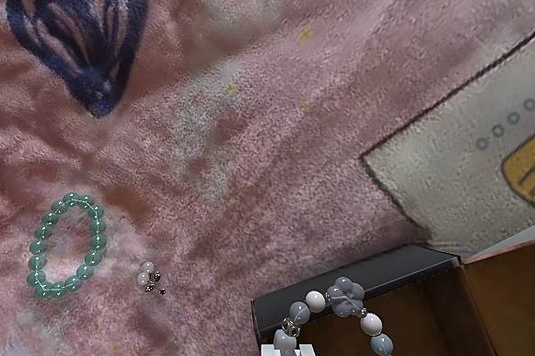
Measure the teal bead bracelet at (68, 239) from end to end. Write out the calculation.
Real span ≈ 7.3 cm
Edges: (52, 297), (82, 195)
Span in pixels = sqrt((82 - 52)^2 + (297 - 195)^2) = 106 px
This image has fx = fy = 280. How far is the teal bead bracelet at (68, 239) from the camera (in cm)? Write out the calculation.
Distance from the camera = focal length * real span / span in pixels = 280 * 7.3 / 106 = 19.3 cm
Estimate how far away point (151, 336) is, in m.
0.196
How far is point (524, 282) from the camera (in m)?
0.139
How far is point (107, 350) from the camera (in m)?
0.194
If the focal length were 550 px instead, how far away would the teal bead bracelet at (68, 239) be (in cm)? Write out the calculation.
Distance from the camera = focal length * real span / span in pixels = 550 * 7.3 / 106 = 37.9 cm
